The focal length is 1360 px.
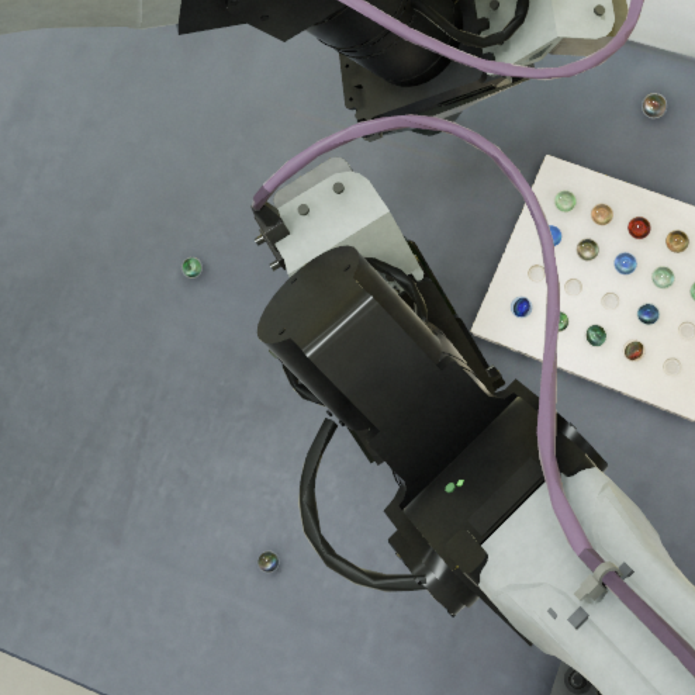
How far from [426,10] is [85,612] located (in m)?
0.437

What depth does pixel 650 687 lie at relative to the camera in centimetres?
43.0

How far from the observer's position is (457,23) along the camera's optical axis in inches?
26.86

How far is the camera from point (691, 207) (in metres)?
0.825

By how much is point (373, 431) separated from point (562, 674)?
269mm

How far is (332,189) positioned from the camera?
2.154 feet

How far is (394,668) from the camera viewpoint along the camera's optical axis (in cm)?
81.2

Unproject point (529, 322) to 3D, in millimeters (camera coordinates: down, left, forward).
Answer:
(-15, -112, 831)

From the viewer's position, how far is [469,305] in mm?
850

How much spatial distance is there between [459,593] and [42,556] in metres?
0.407

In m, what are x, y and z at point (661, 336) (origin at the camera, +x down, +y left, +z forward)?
(-0.006, -0.189, 0.813)

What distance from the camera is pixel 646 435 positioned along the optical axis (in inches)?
31.88

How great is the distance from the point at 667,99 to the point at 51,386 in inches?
17.29

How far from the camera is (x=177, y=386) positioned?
34.58 inches

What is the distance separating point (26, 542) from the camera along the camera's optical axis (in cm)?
87.7

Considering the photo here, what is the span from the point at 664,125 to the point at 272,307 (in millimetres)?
364

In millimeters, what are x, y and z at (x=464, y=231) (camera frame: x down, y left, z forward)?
(-74, -75, 861)

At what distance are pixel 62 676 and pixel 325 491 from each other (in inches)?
7.64
